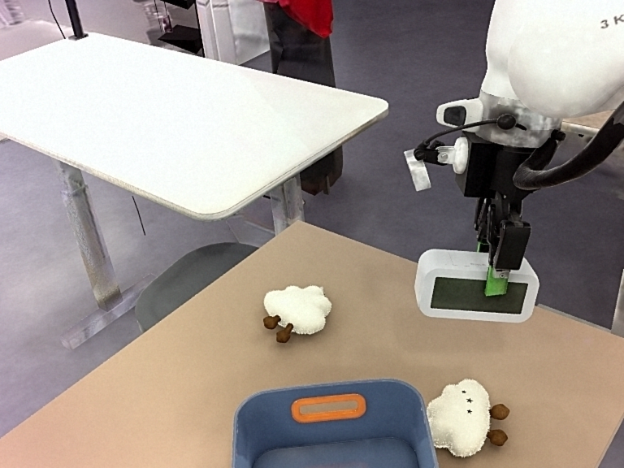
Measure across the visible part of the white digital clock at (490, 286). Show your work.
Physical size ≈ 14.0 cm
Edges: (415, 281), (537, 290)
Apparent size = sqrt((537 - 415)^2 + (290 - 281)^2) = 122 px
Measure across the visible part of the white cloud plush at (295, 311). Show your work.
Physical size ≈ 9.7 cm
Edges: (263, 320), (330, 303)
Apparent size = sqrt((330 - 263)^2 + (320 - 303)^2) = 69 px
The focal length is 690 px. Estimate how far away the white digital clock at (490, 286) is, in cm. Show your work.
Distance = focal length * physical size / apparent size = 690 * 14.0 / 122 = 79.2 cm
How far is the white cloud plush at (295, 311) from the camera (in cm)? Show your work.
Distance = focal length * physical size / apparent size = 690 * 9.7 / 69 = 97.0 cm
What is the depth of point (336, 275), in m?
1.074
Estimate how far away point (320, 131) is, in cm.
154.1
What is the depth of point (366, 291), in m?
1.037
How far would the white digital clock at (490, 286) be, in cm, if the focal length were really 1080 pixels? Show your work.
Distance = focal length * physical size / apparent size = 1080 * 14.0 / 122 = 123.9 cm
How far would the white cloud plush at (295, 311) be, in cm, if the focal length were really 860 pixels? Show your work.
Distance = focal length * physical size / apparent size = 860 * 9.7 / 69 = 120.9 cm
